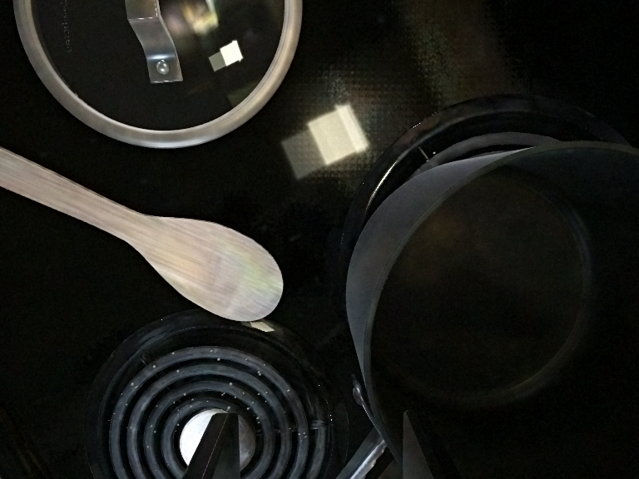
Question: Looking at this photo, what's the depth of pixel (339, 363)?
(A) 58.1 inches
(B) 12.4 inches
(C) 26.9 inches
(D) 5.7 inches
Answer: B

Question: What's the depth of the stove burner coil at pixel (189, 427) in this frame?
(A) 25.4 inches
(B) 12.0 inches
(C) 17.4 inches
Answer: B

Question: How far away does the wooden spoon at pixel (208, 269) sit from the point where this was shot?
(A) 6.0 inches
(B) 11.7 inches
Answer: B

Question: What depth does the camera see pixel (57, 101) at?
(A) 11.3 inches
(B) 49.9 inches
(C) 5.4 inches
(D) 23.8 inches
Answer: A

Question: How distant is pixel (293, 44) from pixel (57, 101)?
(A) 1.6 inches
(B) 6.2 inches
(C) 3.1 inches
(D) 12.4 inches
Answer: B

